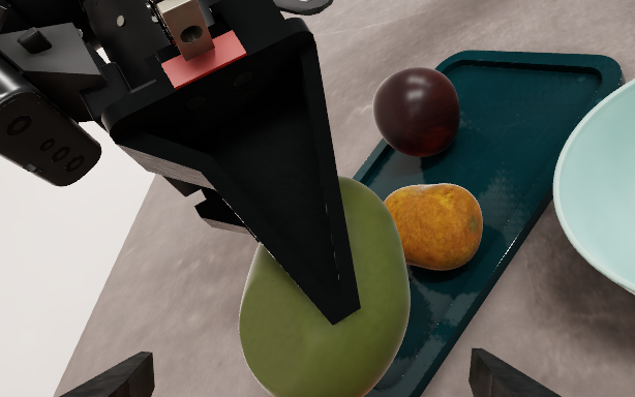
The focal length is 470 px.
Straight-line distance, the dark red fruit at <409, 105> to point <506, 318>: 15cm.
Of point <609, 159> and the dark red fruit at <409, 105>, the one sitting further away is the dark red fruit at <409, 105>.
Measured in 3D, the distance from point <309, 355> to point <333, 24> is 56cm.
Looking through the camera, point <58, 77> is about 16cm away.
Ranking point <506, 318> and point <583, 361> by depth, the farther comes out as point <506, 318>.
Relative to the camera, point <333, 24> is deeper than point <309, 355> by 49cm.
